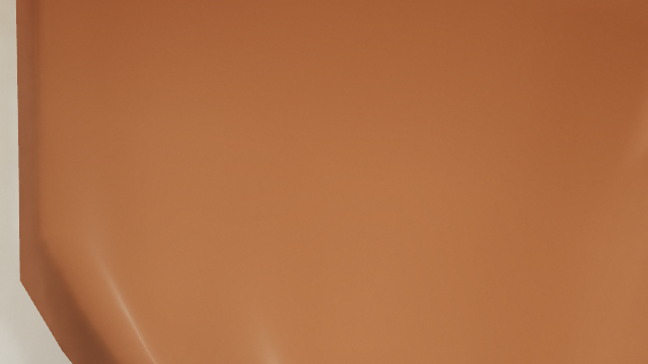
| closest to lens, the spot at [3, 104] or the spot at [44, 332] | The spot at [3, 104]. |
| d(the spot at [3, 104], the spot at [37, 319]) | 17.9 cm. |
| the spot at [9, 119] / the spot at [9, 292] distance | 13.3 cm. |
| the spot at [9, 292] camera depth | 49.2 cm. |
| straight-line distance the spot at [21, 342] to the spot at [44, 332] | 2.2 cm. |
